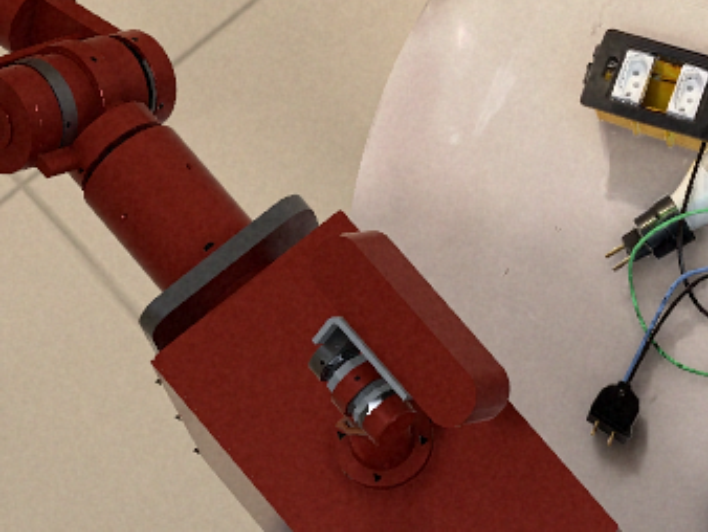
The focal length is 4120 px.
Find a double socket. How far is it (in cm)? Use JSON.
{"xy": [642, 95], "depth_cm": 326.3}
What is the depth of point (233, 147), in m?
4.169
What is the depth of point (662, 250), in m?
3.244
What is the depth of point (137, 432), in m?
4.061
